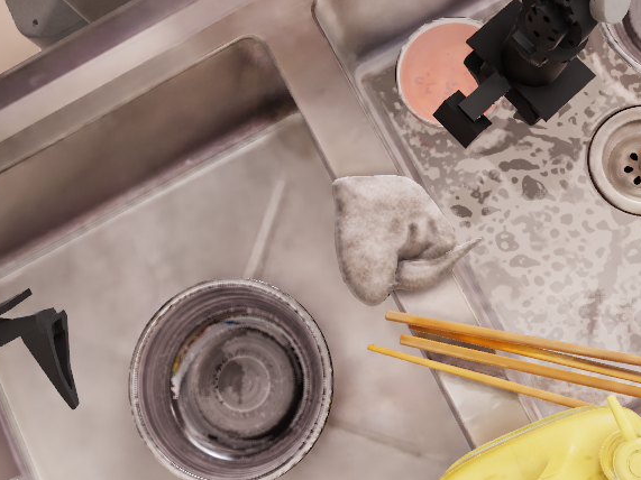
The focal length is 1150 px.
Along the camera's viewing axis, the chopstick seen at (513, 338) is 90.8cm out.
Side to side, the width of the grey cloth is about 11.9cm.
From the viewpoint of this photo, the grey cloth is 93.4cm away.
